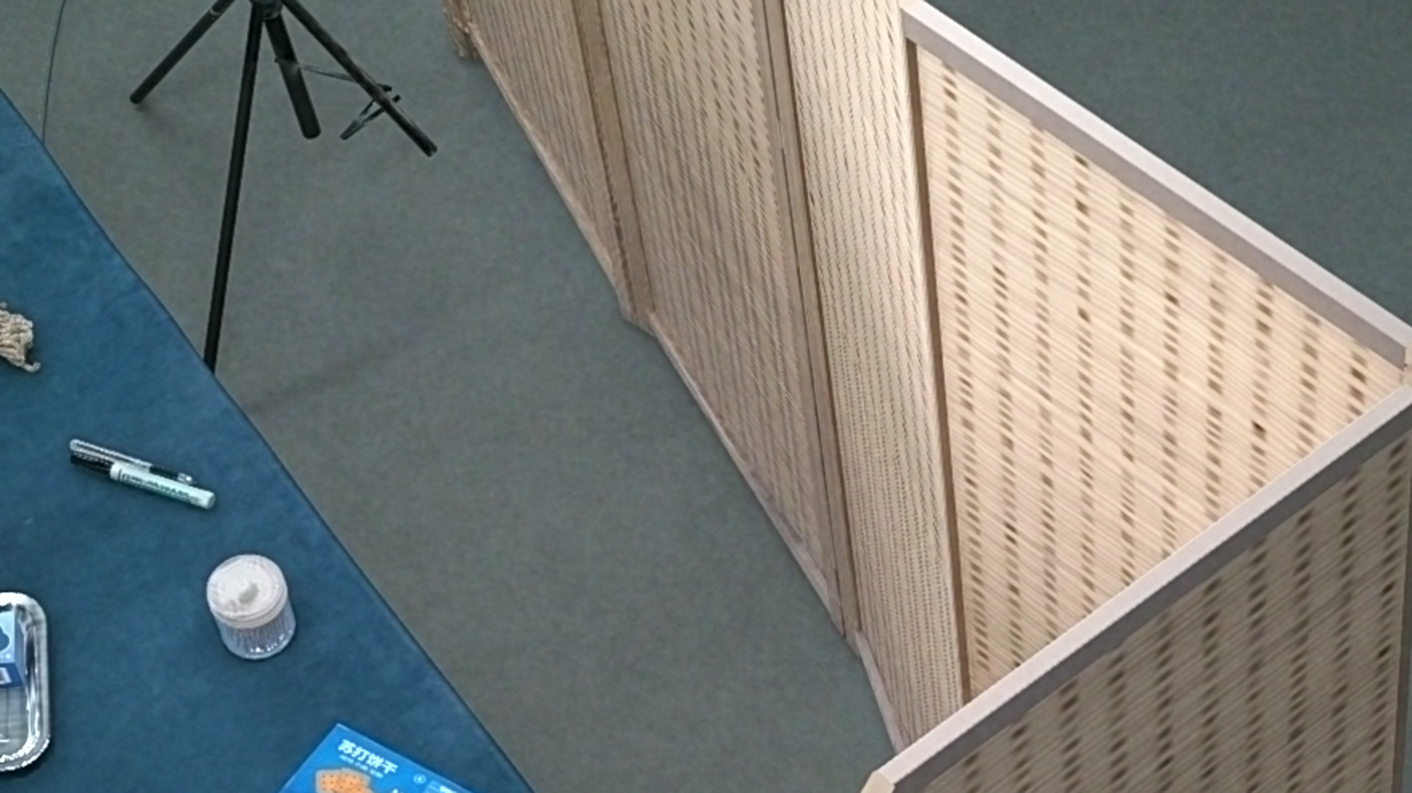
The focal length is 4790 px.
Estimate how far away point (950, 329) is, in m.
3.790
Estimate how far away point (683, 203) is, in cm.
502.8
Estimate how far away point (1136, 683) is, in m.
3.269
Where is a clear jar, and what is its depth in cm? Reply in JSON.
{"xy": [246, 642], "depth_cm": 439.4}
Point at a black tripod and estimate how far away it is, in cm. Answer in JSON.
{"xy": [270, 10], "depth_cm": 529.3}
